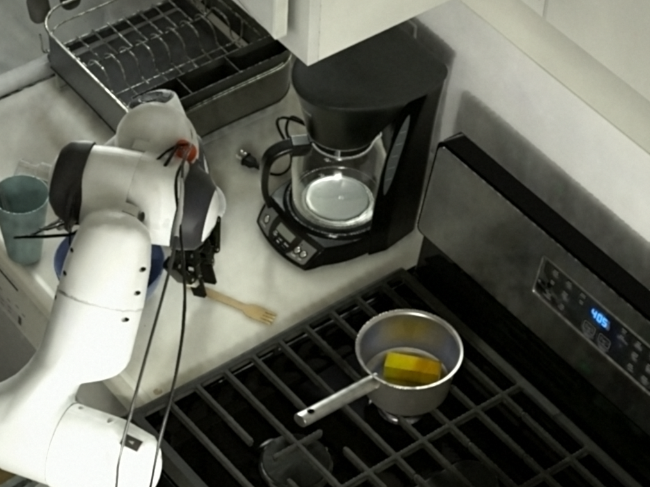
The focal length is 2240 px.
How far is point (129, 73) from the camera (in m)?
3.819
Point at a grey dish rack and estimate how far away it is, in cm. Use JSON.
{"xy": [65, 59], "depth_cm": 371.1}
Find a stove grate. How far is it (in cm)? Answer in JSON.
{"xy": [251, 355], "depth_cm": 334.2}
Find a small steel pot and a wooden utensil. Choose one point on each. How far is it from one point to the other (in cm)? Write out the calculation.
Small steel pot: at (413, 329), depth: about 331.6 cm
Wooden utensil: at (252, 309), depth: about 345.2 cm
Gap across the image: about 24.0 cm
Depth gap = 345.2 - 331.6 = 13.6 cm
Straight-line distance = sqrt(gap across the image^2 + depth gap^2) = sqrt(24.0^2 + 13.6^2) = 27.6 cm
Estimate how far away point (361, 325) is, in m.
3.454
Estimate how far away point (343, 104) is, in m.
3.316
